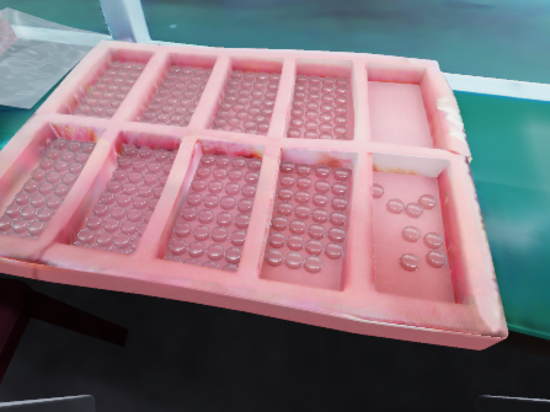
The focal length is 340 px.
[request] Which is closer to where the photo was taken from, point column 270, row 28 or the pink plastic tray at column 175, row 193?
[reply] the pink plastic tray at column 175, row 193
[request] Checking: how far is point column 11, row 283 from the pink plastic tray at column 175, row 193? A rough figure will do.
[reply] 54 centimetres
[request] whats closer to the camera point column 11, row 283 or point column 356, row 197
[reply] point column 356, row 197
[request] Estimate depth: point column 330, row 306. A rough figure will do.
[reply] 22 centimetres
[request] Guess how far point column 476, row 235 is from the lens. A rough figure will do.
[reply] 26 centimetres
